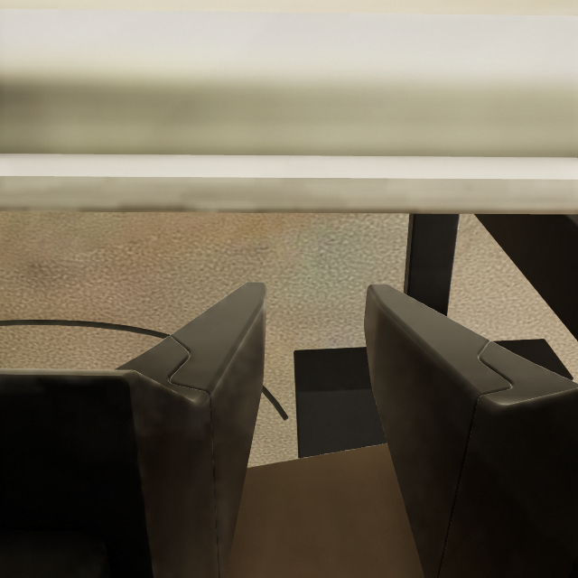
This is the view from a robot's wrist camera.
Please report the distance between the lens and the surface at column 290, row 42.
about 68 mm
Please report the distance between the lens and the surface at column 37, row 351.
about 1039 mm
Please report the distance between the lens and the surface at column 320, row 188.
about 69 mm
Please report the distance between the lens and the surface at column 399, row 332.
about 86 mm
Please report the distance between the lens and the surface at column 456, row 69.
about 70 mm
Please report the distance between the lens and the surface at column 512, row 456.
about 54 mm
Estimate how far from the lens the surface at column 23, row 223 is.
about 899 mm
From the surface at column 399, row 332, how far is the surface at column 23, row 223?
about 945 mm
